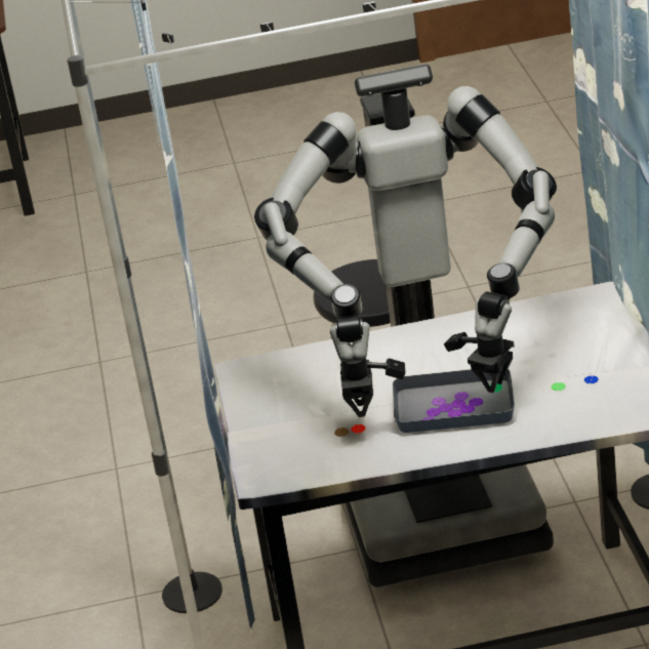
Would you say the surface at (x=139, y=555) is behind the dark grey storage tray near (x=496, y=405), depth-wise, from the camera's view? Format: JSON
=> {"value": true}
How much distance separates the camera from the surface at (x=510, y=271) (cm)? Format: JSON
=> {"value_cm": 422}
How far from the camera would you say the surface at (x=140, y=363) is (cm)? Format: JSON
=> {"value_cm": 376}
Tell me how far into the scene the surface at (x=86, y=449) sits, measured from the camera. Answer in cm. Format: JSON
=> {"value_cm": 575}
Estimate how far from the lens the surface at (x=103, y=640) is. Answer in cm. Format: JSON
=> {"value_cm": 500}
